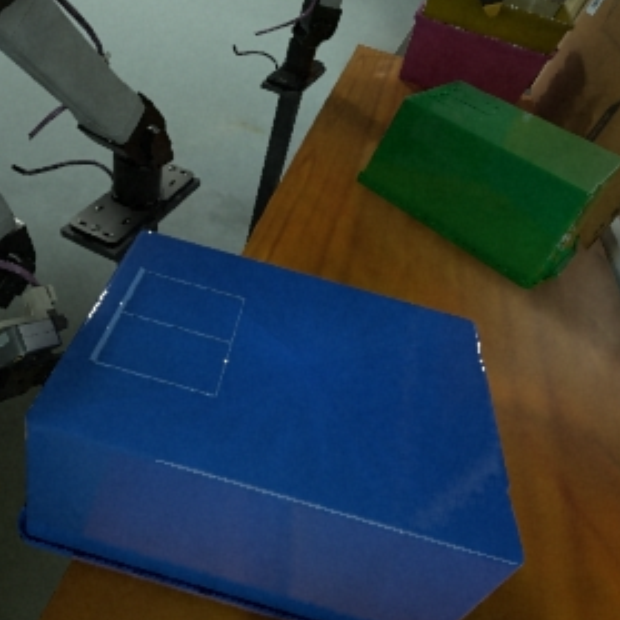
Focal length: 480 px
What distance separates the yellow plastic bin at <554, 23> from the blue plastic bin at <287, 472>? A rough figure will do. Tell me briefly. Answer: About 116 cm.
Give me the depth of the green plastic bin at <447, 156>. A rough figure will do. Tell me briefly. Answer: Estimated at 71 cm.
Would you say the blue plastic bin at <287, 472> is behind the spot at <278, 161>, depth-wise, from the camera's view? Answer: No.
How much farther from the camera is the spot at <616, 407> than the spot at <350, 350>? A rough figure will do. Answer in a sentence. Answer: The spot at <616, 407> sits 26 cm further back.
Find the depth of the yellow plastic bin at <554, 23>. A rough figure will do. Tell me briefly. Answer: Looks like 105 cm.
please estimate depth for the spot at <414, 147>
A rough figure will do. Answer in a sentence. Answer: It's roughly 73 cm from the lens.
Looking at this photo, is the spot at <390, 490> farther from the camera than the spot at <618, 330>? Answer: No.
